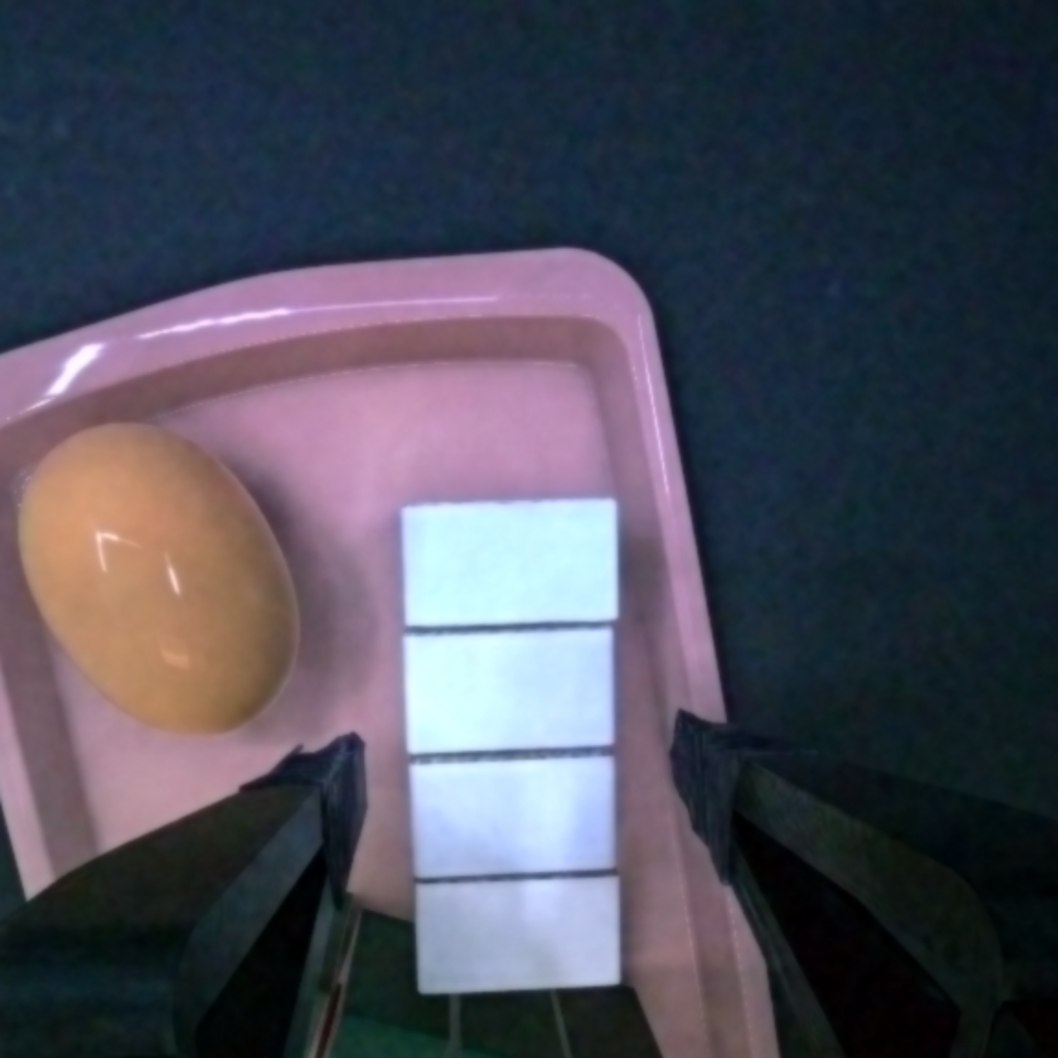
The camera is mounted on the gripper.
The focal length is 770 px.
how long is the thing, the brown egg
5.8 centimetres
What is the real-world size of the long segmented block at its longest?
3.6 centimetres
With the gripper opened to 3.2 centimetres, will the long segmented block fit between the fingers?
yes
Ignore everything else; how wide is the brown egg?
4.0 centimetres
Tell me how far into the scene the brown egg sits, measured from the camera.
12.7 centimetres
the depth at the long segmented block?
13.7 centimetres
